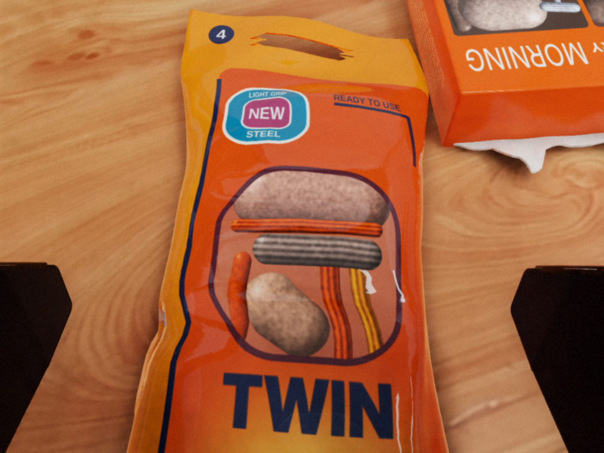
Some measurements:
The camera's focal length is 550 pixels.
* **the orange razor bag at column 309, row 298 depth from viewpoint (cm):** 12
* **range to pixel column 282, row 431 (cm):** 11
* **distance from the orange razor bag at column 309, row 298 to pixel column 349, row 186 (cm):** 3
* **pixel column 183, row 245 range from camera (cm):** 13
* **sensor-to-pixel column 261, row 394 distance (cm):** 11
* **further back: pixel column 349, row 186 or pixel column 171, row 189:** pixel column 171, row 189
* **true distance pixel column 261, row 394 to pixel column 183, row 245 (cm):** 4
